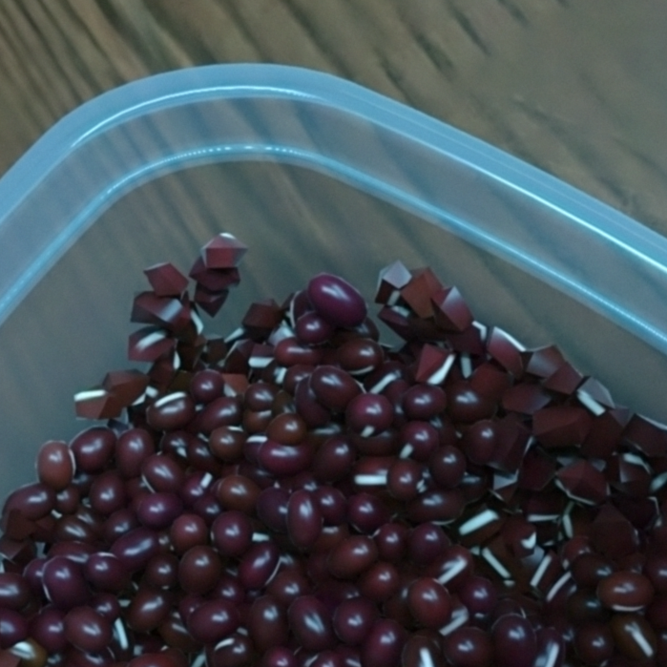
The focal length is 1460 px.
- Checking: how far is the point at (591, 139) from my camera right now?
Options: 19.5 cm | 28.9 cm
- 28.9 cm
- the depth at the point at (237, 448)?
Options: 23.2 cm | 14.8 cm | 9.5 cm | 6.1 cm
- 23.2 cm
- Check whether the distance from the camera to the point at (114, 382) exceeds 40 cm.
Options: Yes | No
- No
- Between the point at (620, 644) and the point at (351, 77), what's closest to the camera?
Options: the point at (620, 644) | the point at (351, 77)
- the point at (620, 644)
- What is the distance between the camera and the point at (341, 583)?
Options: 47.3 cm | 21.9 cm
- 21.9 cm
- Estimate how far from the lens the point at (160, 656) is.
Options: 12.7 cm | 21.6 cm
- 21.6 cm
